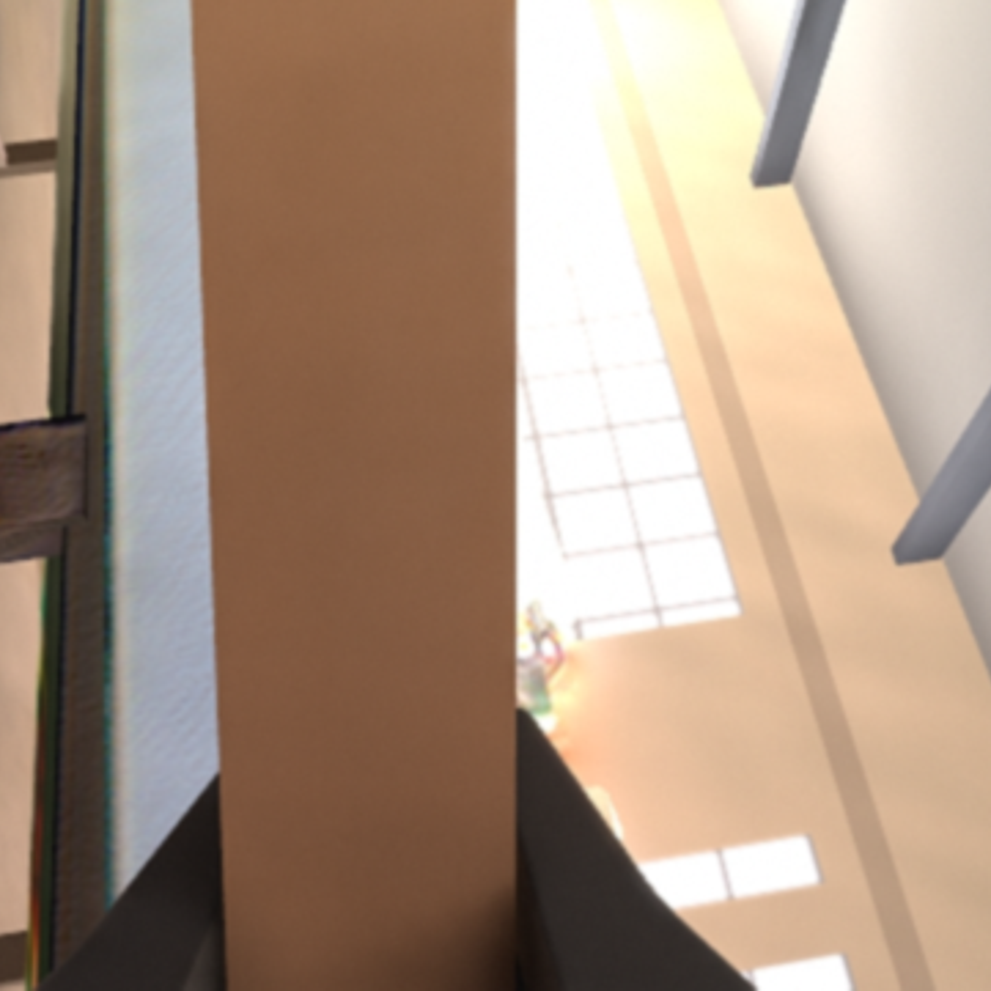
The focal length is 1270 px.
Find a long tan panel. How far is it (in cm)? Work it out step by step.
Location: (380, 775)
Edge pixels: (203, 332), (516, 332)
Size in pixels = 516 − 203 = 313 px
Actual size ≈ 1.8 cm
Depth = focal length × actual size / size in pixels = 1270 × 1.8 / 313 = 7.3 cm
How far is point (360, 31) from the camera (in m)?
0.070
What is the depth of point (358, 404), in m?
0.074
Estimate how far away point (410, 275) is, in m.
0.073
